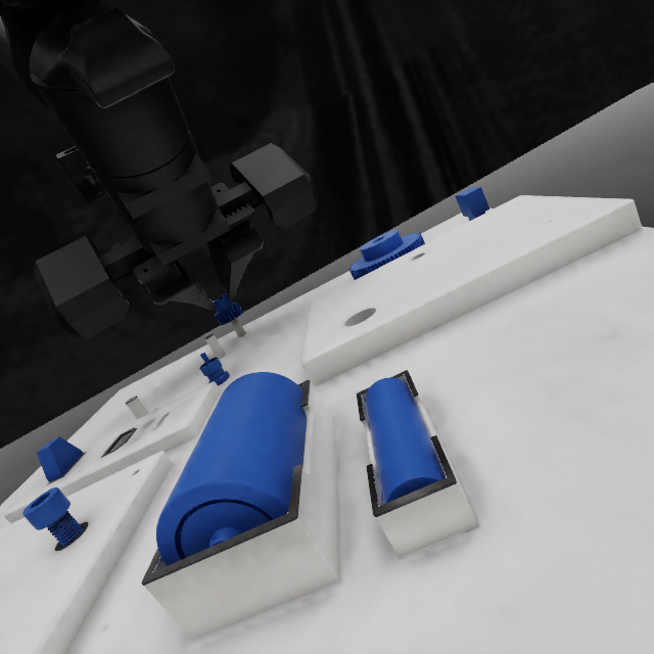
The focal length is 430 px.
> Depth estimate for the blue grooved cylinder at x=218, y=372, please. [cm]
27.3
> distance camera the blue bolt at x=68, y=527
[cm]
15.6
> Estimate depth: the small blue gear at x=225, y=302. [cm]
35.9
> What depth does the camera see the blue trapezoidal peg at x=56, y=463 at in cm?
23.4
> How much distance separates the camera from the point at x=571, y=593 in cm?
6.9
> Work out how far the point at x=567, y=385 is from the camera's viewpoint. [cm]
11.3
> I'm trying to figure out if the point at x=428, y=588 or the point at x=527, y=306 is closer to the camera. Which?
point at x=428, y=588
